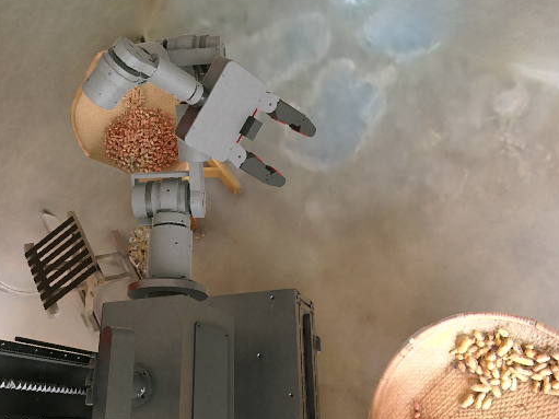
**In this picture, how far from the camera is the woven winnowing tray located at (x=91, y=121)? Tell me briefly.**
Roughly 6.1 ft from the viewpoint.

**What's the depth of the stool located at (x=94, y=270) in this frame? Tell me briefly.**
About 5.6 ft.

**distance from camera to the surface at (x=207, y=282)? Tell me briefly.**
6.2 ft from the camera.

